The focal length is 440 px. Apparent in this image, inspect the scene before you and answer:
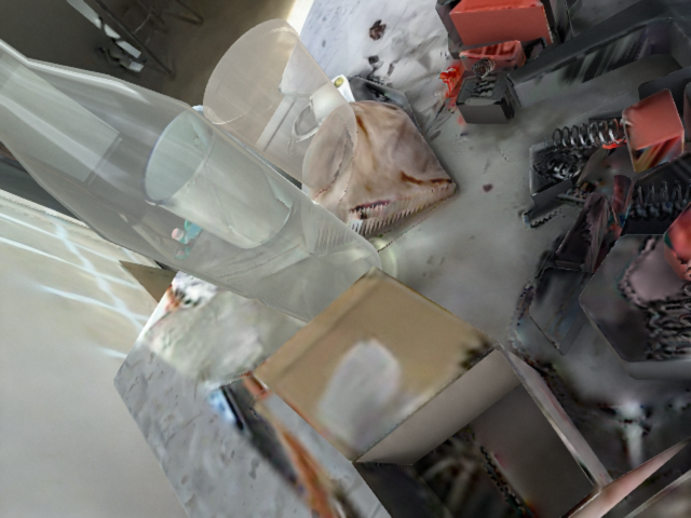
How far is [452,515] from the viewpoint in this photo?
20.5 centimetres

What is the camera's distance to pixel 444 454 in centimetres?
21.7

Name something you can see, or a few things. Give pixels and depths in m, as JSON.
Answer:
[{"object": "black clamp", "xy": [584, 50], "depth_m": 0.224}, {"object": "small open carton", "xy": [396, 379], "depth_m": 0.188}, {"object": "clear bottle", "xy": [214, 221], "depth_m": 0.179}]

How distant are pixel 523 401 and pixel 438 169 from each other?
0.470 ft

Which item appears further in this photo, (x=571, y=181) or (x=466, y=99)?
(x=466, y=99)

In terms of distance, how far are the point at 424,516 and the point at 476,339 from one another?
80mm

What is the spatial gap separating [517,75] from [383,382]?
177 millimetres

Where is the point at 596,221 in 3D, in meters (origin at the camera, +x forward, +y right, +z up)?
(0.200, 0.114, 0.017)

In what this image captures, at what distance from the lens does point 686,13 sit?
0.207 metres

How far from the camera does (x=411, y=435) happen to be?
192mm

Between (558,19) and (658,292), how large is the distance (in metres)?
0.168

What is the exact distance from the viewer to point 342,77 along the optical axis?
1.161ft

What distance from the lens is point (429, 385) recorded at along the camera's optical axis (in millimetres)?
177

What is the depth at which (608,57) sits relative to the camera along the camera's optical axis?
0.227 m

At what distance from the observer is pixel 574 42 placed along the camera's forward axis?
0.745 ft

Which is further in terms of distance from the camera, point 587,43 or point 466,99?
point 466,99

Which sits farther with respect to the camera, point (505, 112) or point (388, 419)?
point (505, 112)

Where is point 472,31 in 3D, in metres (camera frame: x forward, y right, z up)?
(0.270, 0.078, 0.139)
